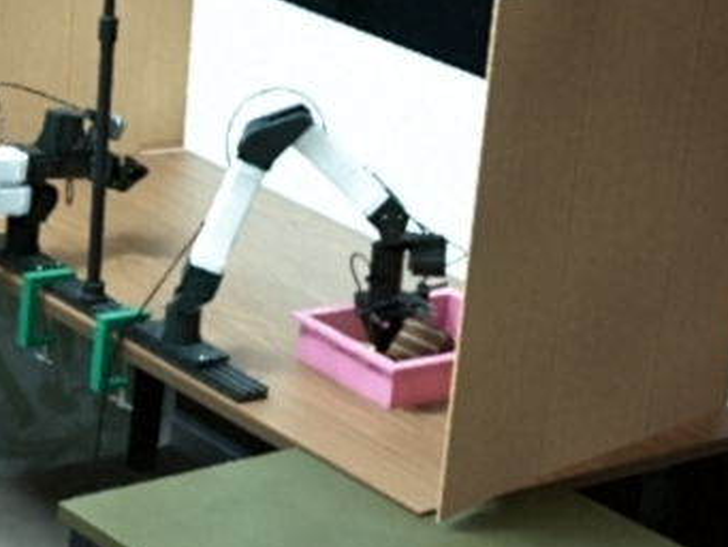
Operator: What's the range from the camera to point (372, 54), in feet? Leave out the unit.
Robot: 16.6
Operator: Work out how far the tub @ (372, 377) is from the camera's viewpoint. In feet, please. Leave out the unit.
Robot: 14.0
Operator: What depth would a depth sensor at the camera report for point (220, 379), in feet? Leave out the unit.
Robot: 13.9
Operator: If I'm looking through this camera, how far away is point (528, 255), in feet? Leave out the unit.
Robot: 12.6
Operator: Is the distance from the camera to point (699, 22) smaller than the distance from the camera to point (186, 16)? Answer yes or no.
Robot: Yes.
